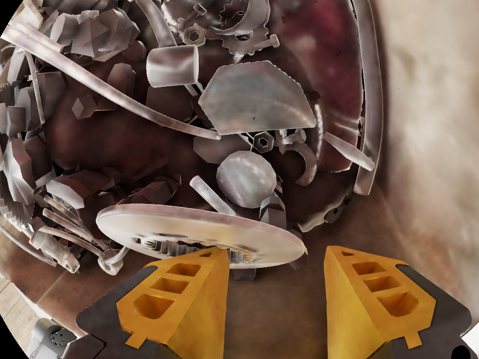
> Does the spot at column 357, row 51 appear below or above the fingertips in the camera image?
above
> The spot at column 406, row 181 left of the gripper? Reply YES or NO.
NO
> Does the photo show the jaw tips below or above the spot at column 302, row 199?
below
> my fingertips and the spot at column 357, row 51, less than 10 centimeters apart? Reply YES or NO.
NO
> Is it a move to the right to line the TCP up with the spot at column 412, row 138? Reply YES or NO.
YES
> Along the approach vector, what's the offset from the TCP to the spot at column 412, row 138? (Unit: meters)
0.032 meters
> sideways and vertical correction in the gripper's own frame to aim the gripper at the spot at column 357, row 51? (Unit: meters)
0.061 meters right, 0.105 meters up
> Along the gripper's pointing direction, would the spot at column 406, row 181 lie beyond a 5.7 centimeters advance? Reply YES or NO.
NO
